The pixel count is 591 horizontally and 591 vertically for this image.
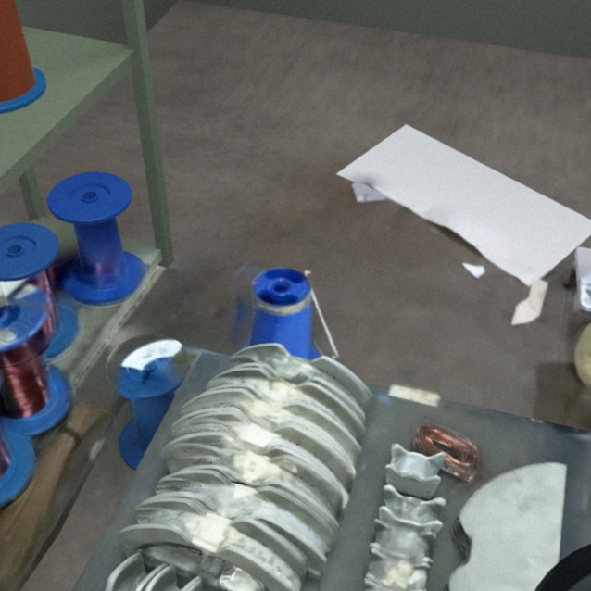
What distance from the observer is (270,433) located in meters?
0.761

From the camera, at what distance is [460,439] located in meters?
0.825

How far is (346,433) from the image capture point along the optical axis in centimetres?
78.8

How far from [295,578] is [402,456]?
16.7 cm

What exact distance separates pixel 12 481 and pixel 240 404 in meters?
1.196

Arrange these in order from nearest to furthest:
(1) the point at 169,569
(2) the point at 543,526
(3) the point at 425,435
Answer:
(1) the point at 169,569 → (2) the point at 543,526 → (3) the point at 425,435

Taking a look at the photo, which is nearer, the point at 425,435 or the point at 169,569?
the point at 169,569

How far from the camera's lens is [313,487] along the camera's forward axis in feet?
2.435

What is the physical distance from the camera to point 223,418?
2.519 feet

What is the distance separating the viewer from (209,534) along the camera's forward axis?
0.689m

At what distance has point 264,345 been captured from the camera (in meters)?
0.842

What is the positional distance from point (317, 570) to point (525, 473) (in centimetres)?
22.7

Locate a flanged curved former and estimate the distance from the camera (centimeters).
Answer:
(308, 412), 77.9 centimeters

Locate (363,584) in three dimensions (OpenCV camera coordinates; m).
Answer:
(0.061, 0.257, 0.708)

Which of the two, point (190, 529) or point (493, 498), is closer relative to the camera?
point (190, 529)

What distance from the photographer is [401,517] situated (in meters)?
0.748

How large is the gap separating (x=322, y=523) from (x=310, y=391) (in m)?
0.139

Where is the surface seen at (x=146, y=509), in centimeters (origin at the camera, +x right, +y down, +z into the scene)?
(-13.6, 19.6, 72.6)
